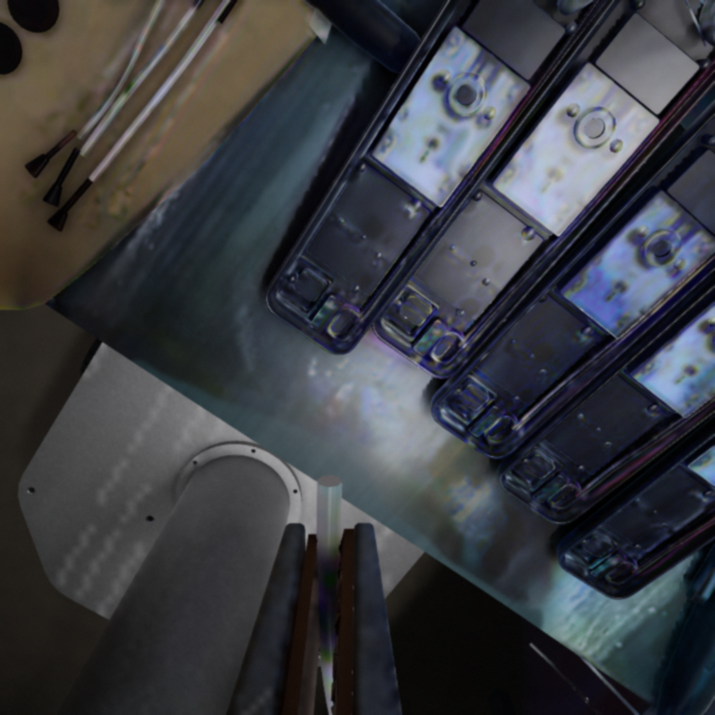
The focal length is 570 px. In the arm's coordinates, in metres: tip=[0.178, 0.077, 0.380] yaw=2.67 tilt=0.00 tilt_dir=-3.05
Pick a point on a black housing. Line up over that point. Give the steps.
Black housing: at (343, 241)
Going straight down, the gripper lands at: (348, 310)
Error right in the image ≈ -0.003 m
Error up in the image ≈ 0.048 m
Image right, in the arm's axes = (cos(yaw), sin(yaw)) = (cos(2.67), sin(2.67)) = (-0.891, 0.454)
Image up, in the arm's axes = (-sin(yaw), cos(yaw)) = (-0.454, -0.891)
Move = error right · image right + error up · image up = -0.003 · (-0.891, 0.454) + 0.048 · (-0.454, -0.891) = (-0.019, -0.044) m
Goal = tip + move = (0.178, 0.077) + (-0.019, -0.044) = (0.159, 0.033) m
Distance to move = √((-0.019)² + (-0.044)²) = 0.048 m
Lined up before the move (within 0.02 m)? 0.048 ≥ 0.02, so no
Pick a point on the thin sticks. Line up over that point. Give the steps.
Thin sticks: at (224, 6)
Going straight down, the gripper lands at: (348, 310)
Error right in the image ≈ -0.076 m
Error up in the image ≈ 0.193 m
Image right, in the arm's axes = (cos(yaw), sin(yaw)) = (cos(2.67), sin(2.67)) = (-0.891, 0.454)
Image up, in the arm's axes = (-sin(yaw), cos(yaw)) = (-0.454, -0.891)
Move = error right · image right + error up · image up = -0.076 · (-0.891, 0.454) + 0.193 · (-0.454, -0.891) = (-0.020, -0.206) m
Goal = tip + move = (0.178, 0.077) + (-0.020, -0.206) = (0.158, -0.129) m
Distance to move = √((-0.020)² + (-0.206)²) = 0.207 m
Lined up before the move (within 0.02 m)? 0.207 ≥ 0.02, so no
